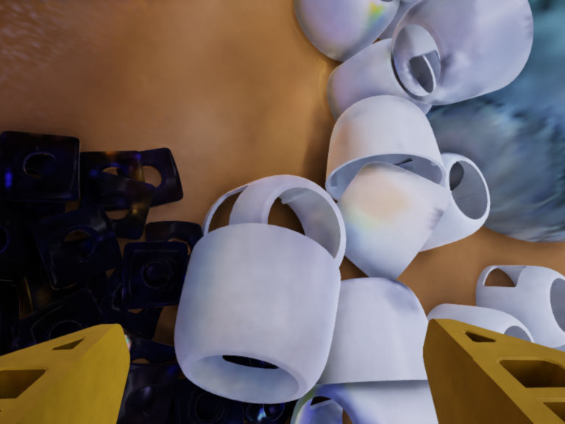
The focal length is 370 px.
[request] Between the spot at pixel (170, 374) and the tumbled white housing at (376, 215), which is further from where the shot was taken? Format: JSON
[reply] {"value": "tumbled white housing at (376, 215)"}
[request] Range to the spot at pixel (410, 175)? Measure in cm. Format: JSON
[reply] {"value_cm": 19.4}
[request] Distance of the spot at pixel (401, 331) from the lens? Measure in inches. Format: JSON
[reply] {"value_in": 6.3}
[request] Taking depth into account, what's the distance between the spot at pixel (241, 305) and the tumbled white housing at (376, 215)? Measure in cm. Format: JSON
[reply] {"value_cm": 9.0}
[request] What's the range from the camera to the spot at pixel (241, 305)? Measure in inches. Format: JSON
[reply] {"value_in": 4.7}
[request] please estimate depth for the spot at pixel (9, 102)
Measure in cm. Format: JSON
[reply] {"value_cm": 15.7}
